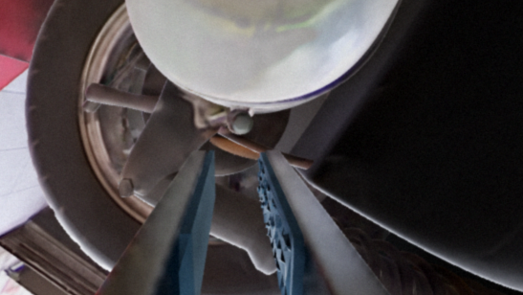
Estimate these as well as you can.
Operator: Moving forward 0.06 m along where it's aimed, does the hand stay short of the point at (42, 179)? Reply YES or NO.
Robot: YES.
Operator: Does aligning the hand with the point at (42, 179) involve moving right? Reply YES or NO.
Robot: NO.
